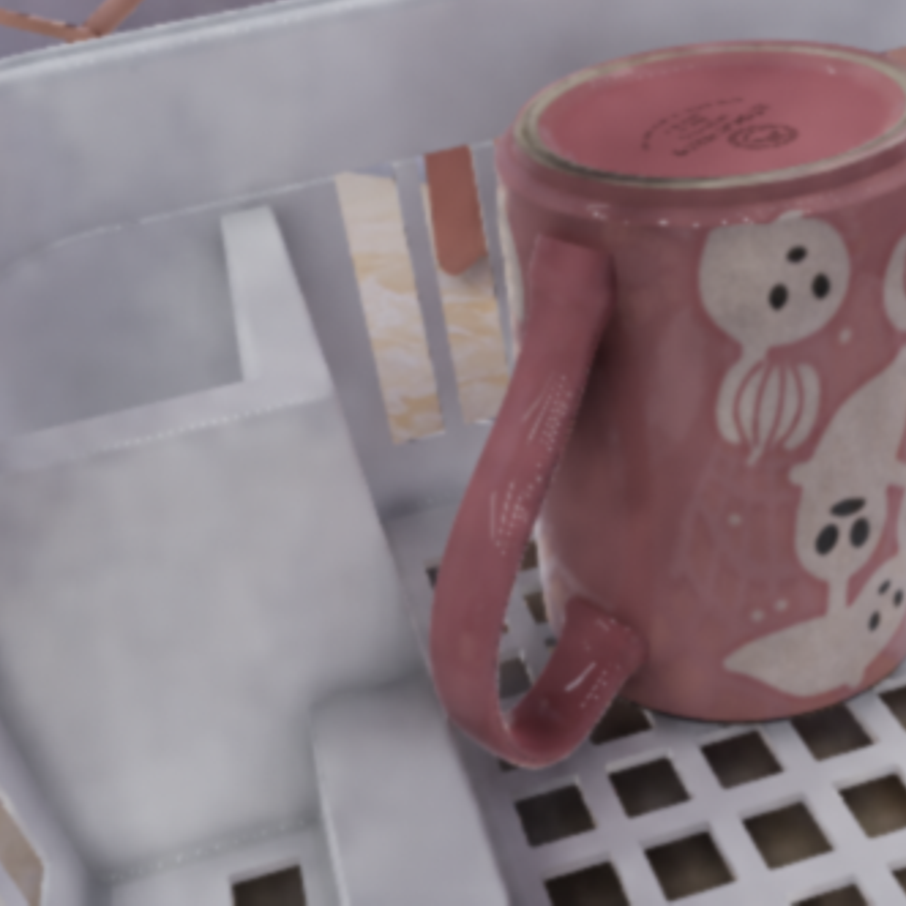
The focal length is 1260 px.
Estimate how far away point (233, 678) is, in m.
0.243
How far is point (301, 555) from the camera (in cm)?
23.5
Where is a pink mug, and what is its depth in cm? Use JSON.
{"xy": [790, 500], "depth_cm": 23.3}
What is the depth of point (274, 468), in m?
0.227
